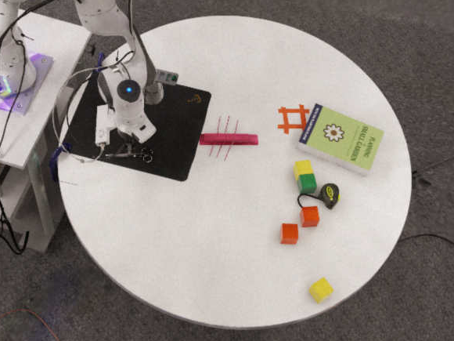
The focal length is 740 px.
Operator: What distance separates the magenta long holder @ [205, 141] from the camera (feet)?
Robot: 8.2
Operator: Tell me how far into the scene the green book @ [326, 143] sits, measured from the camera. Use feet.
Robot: 8.2
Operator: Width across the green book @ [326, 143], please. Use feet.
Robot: 0.8
